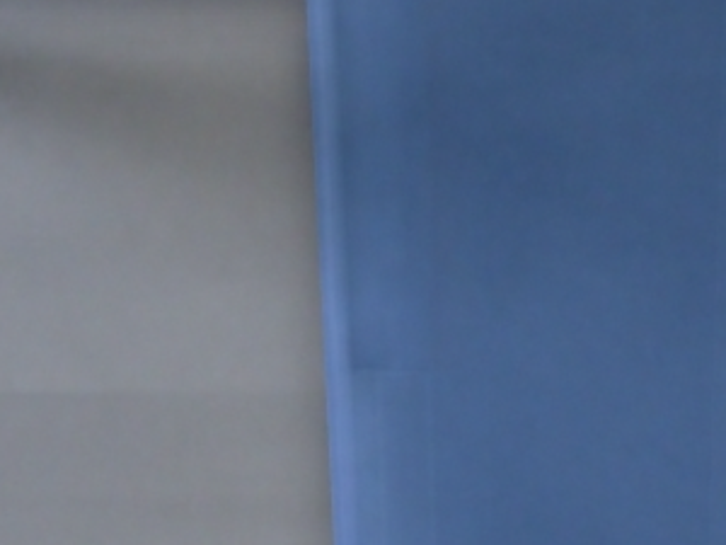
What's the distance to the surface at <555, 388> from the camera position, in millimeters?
Roughly 219 mm
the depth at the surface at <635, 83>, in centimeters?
Roughly 20.2 cm
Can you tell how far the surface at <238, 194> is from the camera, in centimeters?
Roughly 21.7 cm
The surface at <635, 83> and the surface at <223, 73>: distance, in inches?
Roughly 2.8 in
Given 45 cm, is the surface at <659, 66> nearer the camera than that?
Yes
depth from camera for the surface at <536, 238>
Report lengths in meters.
Roughly 0.210 m
